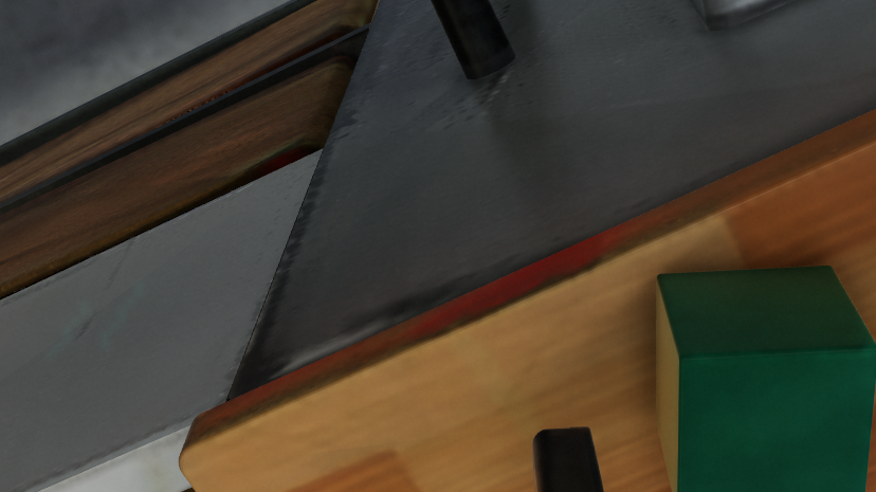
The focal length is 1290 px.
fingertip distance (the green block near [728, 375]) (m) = 0.022
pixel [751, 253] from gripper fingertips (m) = 0.053
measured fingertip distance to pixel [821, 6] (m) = 0.153
